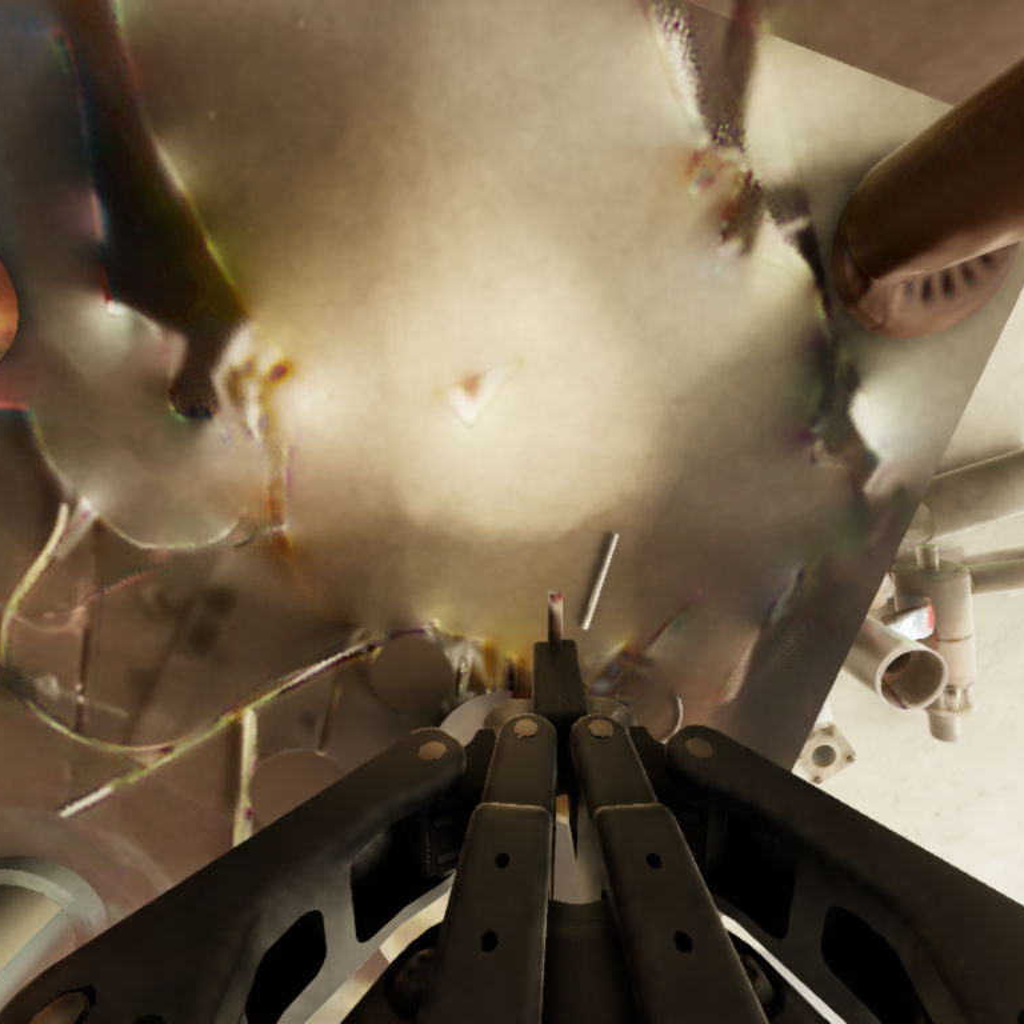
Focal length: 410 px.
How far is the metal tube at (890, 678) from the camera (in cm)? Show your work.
True size: about 13.2 cm
Edges: (880, 699), (911, 640)
Size in pixels = sqrt((911 - 880)^2 + (699 - 640)^2) = 67 px
Distance = focal length * true size / size in pixels = 410 * 13.2 / 67 = 80.8 cm
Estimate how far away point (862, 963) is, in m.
0.062
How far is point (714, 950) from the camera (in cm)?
4.5
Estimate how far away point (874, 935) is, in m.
0.065
